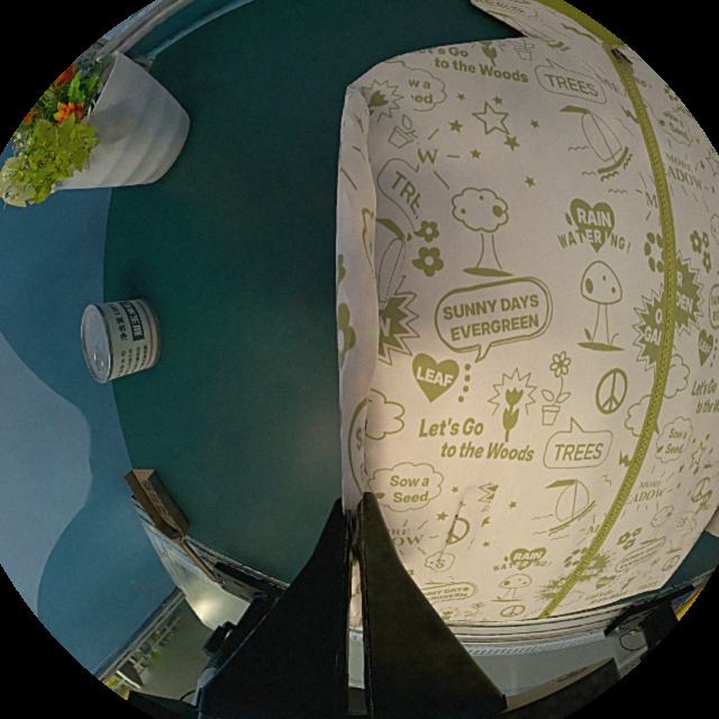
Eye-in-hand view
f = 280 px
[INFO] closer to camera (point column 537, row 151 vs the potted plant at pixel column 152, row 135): Point column 537, row 151
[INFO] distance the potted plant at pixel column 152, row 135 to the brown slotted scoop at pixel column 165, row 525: 0.49m
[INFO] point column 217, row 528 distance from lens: 0.28m
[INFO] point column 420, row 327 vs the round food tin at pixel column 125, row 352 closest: Point column 420, row 327
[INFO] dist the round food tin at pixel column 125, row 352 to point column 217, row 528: 0.23m
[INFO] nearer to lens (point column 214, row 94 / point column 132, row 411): Point column 214, row 94
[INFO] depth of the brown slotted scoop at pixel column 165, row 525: 0.31m
